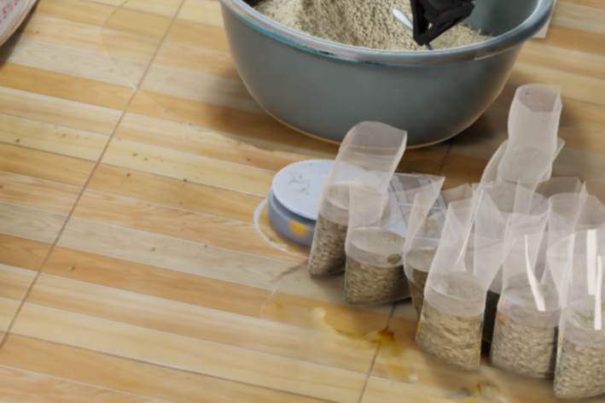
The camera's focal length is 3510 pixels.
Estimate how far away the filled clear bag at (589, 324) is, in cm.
382.7
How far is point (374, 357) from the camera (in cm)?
386.0
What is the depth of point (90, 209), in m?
4.047
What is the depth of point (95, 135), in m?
4.195
